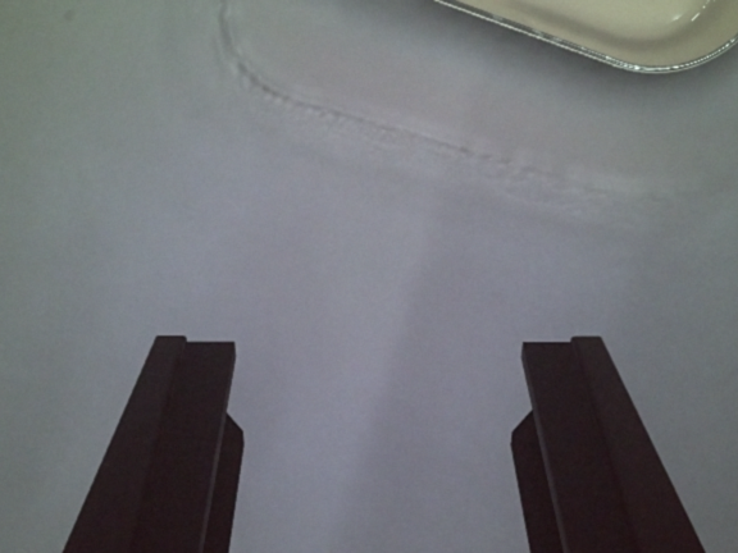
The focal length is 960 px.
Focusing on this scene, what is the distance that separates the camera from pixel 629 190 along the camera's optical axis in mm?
273

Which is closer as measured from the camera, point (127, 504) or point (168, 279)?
point (127, 504)

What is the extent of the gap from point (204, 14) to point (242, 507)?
145 millimetres

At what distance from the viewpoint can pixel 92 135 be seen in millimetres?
269

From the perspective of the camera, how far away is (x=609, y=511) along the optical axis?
0.387ft

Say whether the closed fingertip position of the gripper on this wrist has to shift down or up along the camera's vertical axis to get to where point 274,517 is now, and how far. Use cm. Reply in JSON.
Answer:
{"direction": "down", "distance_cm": 5.5}

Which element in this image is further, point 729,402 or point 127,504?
point 729,402

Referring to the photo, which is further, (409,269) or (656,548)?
(409,269)

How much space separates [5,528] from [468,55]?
0.644ft

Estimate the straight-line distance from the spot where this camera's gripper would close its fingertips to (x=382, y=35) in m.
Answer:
0.140

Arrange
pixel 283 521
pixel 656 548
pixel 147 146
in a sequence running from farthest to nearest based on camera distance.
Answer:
1. pixel 283 521
2. pixel 147 146
3. pixel 656 548

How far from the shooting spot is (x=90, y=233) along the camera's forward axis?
0.274m

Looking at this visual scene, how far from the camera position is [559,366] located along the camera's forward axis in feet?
0.462

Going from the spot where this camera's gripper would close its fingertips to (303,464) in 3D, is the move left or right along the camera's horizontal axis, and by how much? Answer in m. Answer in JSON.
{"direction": "left", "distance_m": 0.021}

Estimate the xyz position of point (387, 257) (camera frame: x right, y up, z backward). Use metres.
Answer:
(0.005, 0.005, -0.276)

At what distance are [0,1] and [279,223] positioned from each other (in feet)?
0.320

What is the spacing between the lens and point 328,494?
0.289 meters

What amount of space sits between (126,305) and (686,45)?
0.172 m

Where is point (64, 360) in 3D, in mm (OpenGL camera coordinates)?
(-89, -25, -280)

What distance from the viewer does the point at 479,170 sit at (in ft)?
0.892

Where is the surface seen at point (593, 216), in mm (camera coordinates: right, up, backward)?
(64, 17, -275)

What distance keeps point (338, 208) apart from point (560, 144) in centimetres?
6.5

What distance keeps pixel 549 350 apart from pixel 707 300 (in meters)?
0.153

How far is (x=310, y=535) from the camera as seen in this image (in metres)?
0.291

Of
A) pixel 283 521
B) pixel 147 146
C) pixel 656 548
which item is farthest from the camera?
pixel 283 521

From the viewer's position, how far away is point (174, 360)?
14.0 cm

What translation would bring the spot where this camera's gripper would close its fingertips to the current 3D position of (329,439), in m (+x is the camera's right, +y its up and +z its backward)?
(-0.013, -0.031, -0.133)
